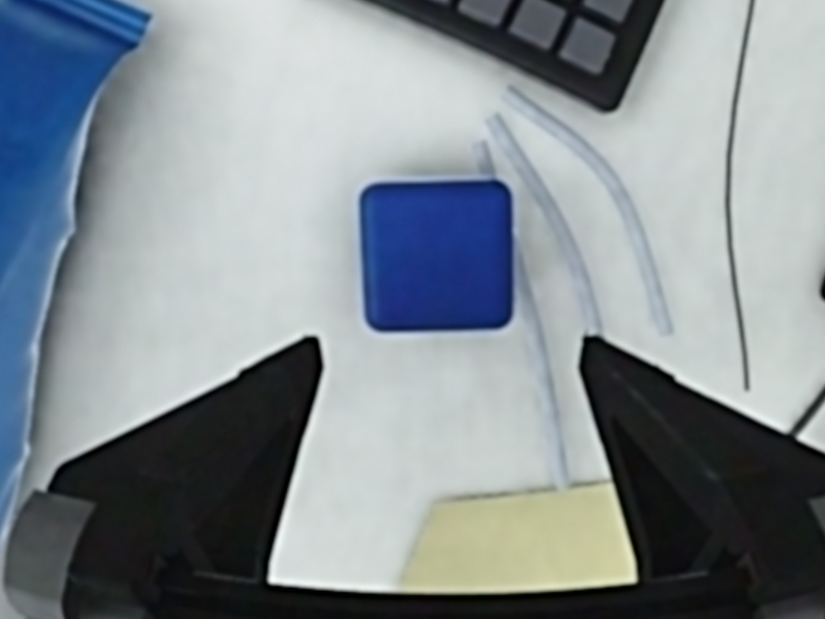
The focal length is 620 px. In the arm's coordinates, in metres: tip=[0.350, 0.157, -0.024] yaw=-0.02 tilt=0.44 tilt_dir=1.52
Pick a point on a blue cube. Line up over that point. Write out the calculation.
Blue cube: at (434, 275)
Spot straight below the gripper: (450, 322)
Gap right in the picture ≈ -0.005 m
Gap up in the picture ≈ 0.015 m
Picture right, in the arm's axes = (cos(yaw), sin(yaw)) = (cos(-0.02), sin(-0.02)) = (1.000, -0.020)
Picture up, in the arm's axes = (-sin(yaw), cos(yaw)) = (0.020, 1.000)
Move = gap right · picture right + gap up · picture up = -0.005 · (1.000, -0.020) + 0.015 · (0.020, 1.000) = (-0.005, 0.015) m
Target = tip + move = (0.350, 0.157) + (-0.005, 0.015) = (0.345, 0.172) m
Distance to move = √((-0.005)² + 0.015²) = 0.016 m
Already lined up (within 0.02 m)? 0.016 < 0.02, so yes
